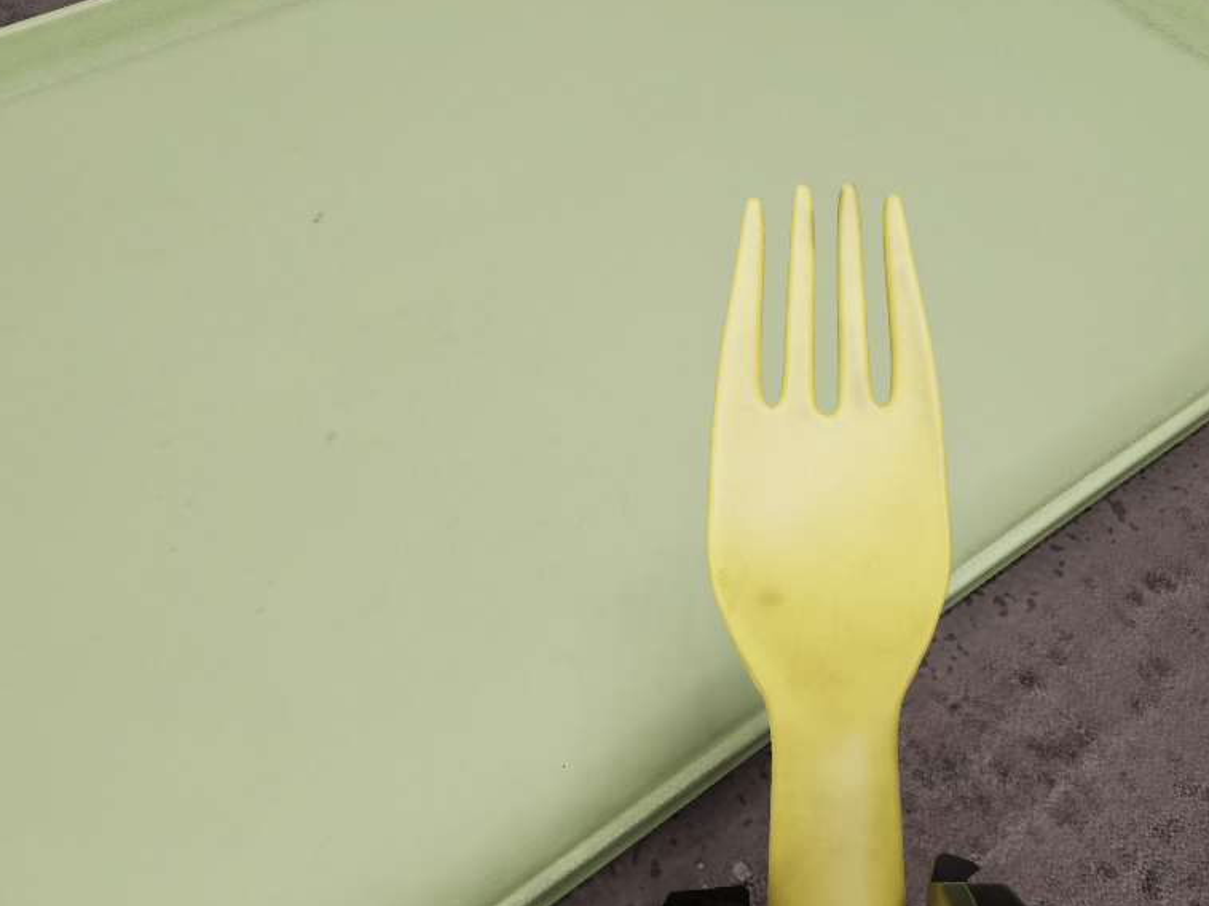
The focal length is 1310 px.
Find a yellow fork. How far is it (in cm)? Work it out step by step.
Location: (830, 677)
Endpoints: (711, 586), (949, 586)
Span in pixels = 949 - 711 = 238 px
Actual span ≈ 2.4 cm
Depth = focal length * actual span / span in pixels = 1310 * 2.4 / 238 = 13.2 cm
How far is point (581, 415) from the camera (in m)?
0.278
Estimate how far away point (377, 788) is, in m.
0.224
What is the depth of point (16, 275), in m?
0.292
